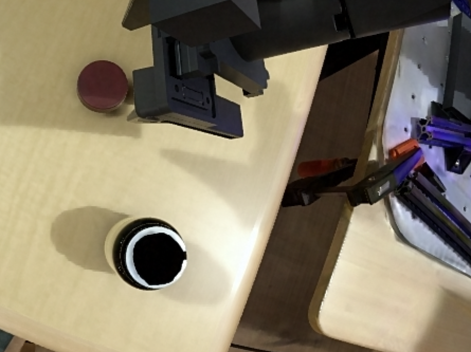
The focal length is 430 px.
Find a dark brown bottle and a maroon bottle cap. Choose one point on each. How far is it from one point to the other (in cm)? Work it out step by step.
Dark brown bottle: pixel (145, 247), depth ≈ 31.8 cm
Maroon bottle cap: pixel (97, 89), depth ≈ 32.3 cm
Gap across the image ≈ 12.7 cm
Depth gap = 32.3 - 31.8 = 0.5 cm
Total distance = sqrt(gap across the image^2 + depth gap^2) = sqrt(12.7^2 + 0.5^2) = 12.7 cm
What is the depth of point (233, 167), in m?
0.36
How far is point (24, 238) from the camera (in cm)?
29.3
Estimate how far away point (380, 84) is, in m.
0.45
